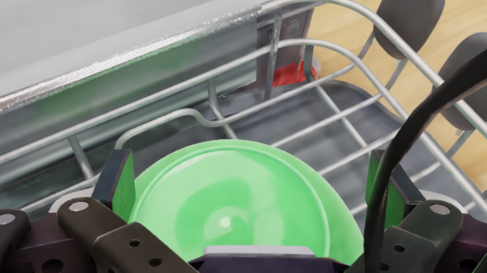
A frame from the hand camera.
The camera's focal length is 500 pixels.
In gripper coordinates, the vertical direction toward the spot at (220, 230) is down.
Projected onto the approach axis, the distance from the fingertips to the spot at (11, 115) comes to 7 cm.
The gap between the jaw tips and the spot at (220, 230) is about 4 cm.
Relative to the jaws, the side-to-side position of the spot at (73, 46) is 14 cm to the left.
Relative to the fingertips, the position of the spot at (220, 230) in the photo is lower.
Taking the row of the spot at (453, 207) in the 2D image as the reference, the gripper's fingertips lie above it.
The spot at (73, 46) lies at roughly 43 cm from the camera.
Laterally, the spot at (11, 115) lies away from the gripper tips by 12 cm to the left.
